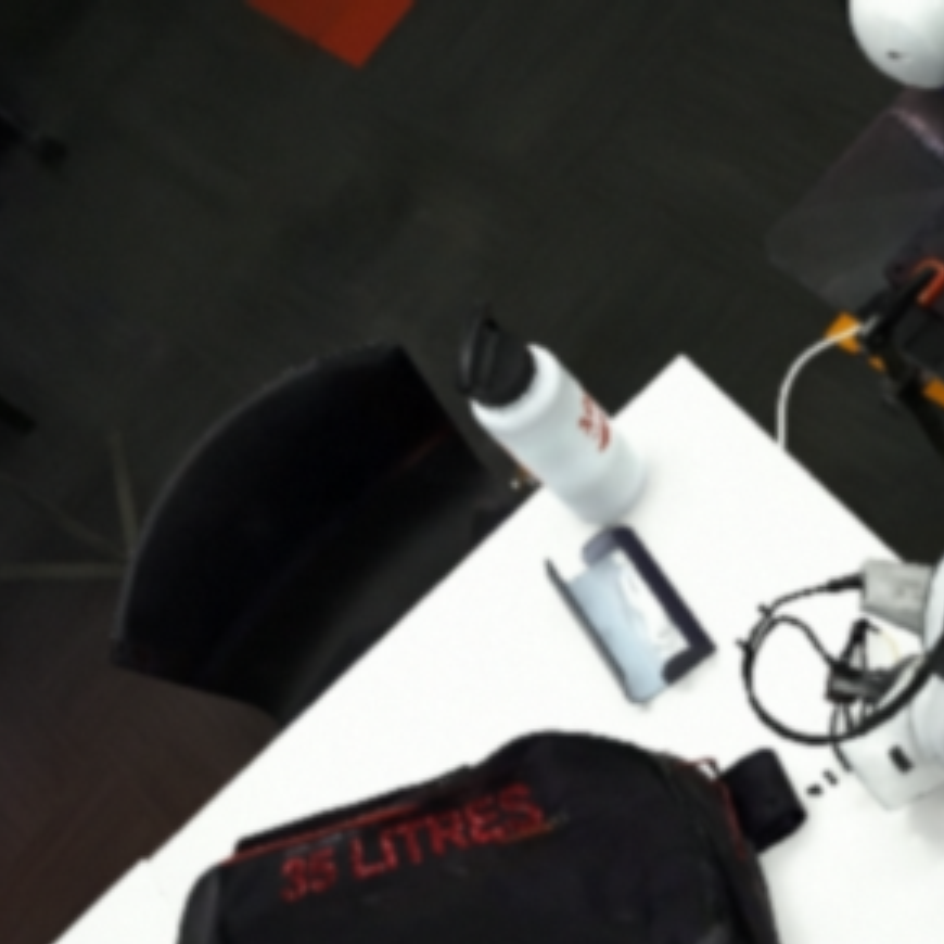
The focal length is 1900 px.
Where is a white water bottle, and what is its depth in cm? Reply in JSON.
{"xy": [571, 418], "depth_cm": 173.3}
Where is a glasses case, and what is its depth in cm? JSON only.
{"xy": [607, 623], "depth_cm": 181.0}
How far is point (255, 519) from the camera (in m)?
2.181
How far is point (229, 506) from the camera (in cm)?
215.3
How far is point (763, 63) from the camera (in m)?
3.009
